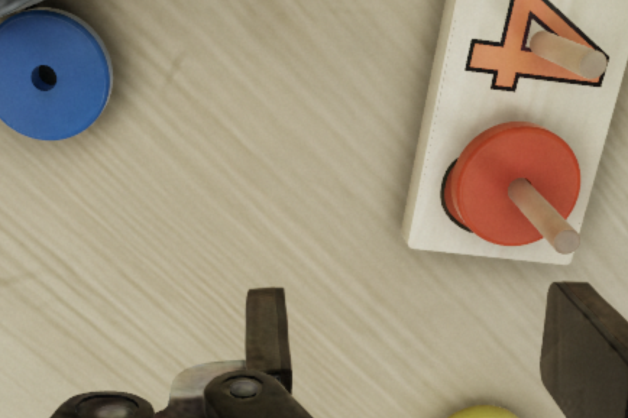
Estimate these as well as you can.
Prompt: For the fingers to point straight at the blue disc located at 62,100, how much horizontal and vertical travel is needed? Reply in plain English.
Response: Roughly 86 mm left and 27 mm up.

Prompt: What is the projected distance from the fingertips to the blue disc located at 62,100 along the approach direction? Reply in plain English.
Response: It's 98 mm.

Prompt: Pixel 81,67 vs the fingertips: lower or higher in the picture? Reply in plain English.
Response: Pixel 81,67 is higher in the picture.

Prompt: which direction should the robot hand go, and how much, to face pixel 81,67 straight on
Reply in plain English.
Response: 80 mm left and 36 mm up, roughly.

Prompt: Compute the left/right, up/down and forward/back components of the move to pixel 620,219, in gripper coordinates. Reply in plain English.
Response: You'd move 91 mm right, 15 mm down and 110 mm forward.

